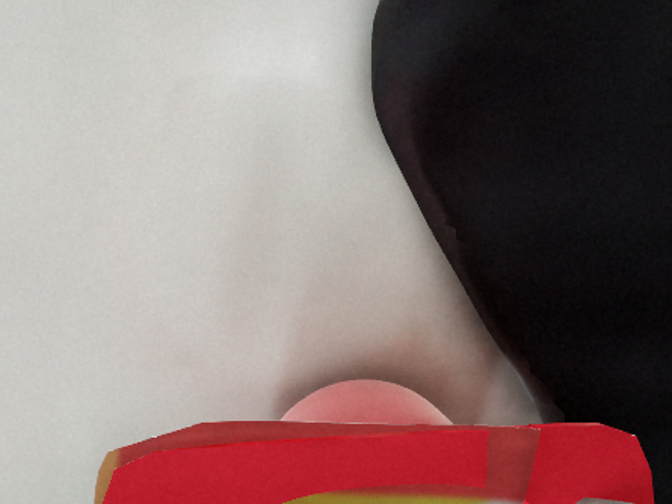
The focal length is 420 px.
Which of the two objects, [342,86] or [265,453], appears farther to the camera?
[342,86]

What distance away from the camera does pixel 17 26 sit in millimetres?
108

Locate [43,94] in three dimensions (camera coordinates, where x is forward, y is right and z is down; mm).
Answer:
(107, -70, -38)

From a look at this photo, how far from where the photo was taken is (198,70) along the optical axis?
10.8cm

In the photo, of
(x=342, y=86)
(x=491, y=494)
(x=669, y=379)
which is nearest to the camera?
(x=491, y=494)

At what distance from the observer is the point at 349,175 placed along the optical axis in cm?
10.7

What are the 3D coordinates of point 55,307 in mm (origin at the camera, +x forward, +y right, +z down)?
(104, -67, 14)

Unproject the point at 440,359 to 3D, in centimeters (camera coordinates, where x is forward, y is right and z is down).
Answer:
(10.4, 2.7, 2.8)

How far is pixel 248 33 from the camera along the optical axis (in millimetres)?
109

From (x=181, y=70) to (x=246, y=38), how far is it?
18 millimetres

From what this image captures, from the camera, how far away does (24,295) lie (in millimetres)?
104

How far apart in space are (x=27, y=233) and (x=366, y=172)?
83mm

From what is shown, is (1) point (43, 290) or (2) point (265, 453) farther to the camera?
(1) point (43, 290)

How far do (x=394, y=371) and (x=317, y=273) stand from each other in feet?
0.103

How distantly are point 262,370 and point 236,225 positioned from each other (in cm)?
3.6

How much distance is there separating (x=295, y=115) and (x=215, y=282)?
4.6 cm

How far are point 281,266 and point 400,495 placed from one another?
0.216 ft

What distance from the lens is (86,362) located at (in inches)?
4.05

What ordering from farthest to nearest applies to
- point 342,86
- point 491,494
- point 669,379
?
point 342,86
point 669,379
point 491,494

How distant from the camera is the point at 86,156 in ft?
0.349

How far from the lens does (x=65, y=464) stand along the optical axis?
101mm

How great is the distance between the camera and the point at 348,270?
0.105m

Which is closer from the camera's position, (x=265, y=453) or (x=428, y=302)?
(x=265, y=453)
